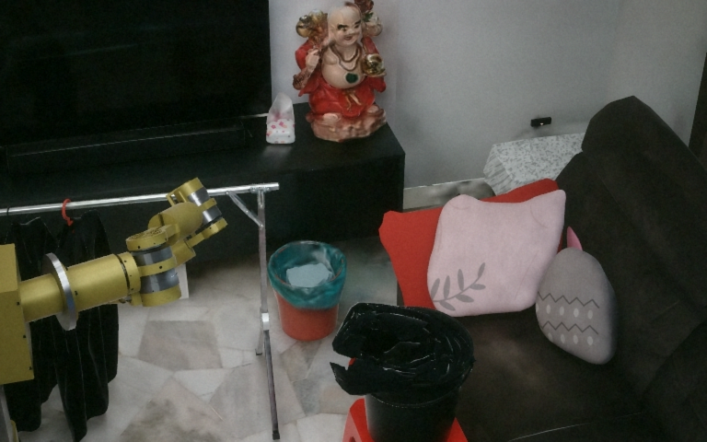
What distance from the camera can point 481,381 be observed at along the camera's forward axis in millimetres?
3542

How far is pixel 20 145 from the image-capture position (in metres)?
4.139

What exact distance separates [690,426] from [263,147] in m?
1.813

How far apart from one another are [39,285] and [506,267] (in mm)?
1539

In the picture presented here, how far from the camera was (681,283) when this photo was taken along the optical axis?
3.421m

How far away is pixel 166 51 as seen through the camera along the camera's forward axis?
13.594 feet

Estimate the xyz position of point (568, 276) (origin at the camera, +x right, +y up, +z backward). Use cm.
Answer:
(63.3, -16.4, -357.8)

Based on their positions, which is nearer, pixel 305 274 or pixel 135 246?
pixel 135 246

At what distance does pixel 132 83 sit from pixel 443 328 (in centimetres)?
158.3

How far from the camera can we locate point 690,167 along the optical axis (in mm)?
3561

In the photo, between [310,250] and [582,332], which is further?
[310,250]

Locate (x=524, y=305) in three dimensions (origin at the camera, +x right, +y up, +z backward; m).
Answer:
(0.513, -0.253, -3.647)

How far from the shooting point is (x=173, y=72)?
13.765ft

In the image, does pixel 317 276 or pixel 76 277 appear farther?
pixel 317 276

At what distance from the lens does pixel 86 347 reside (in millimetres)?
3755

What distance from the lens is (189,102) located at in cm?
427.9

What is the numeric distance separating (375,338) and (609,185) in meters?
0.982
